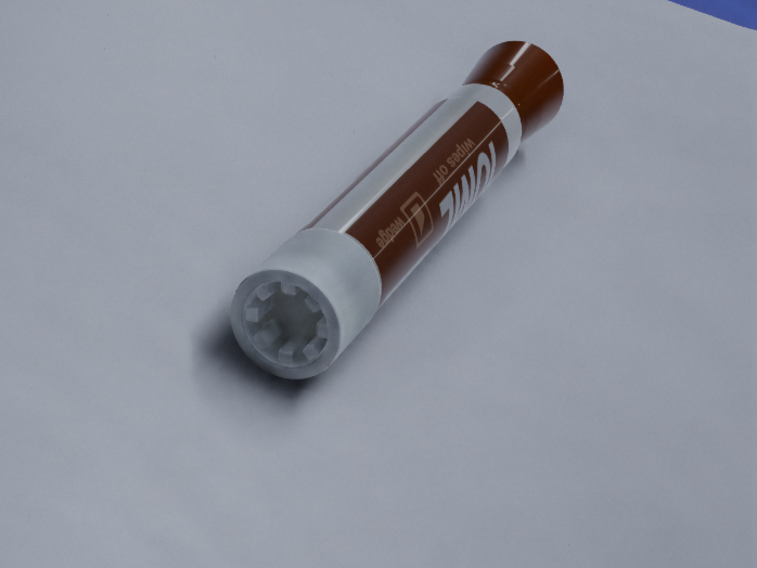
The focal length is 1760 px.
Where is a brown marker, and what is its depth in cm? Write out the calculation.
Pixel: (325, 282)
Edge pixels: (341, 190), (416, 265)
Span in the image = sqrt((416 - 341)**2 + (265 - 190)**2) = 106 px
Real span ~ 1.7 cm
Depth = focal length * real span / span in the image = 1760 * 1.7 / 106 = 28.2 cm
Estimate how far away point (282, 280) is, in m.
0.258
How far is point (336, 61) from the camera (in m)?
0.351
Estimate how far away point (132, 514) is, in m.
0.235
